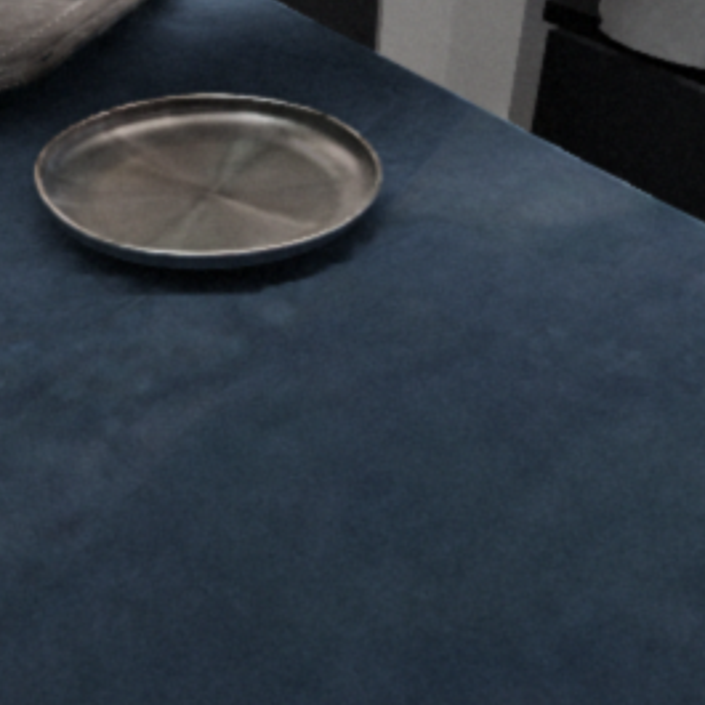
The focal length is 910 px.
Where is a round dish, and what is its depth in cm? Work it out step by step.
Pixel: (182, 184)
Edges: (35, 180), (382, 180)
Size in the image = 382 - 35 = 347 px
Real size ≈ 13.9 cm
Distance = focal length · real size / size in the image = 910 · 13.9 / 347 = 36.5 cm
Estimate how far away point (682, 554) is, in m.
0.226
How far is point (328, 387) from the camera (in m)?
0.274
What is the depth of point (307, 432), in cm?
25.7
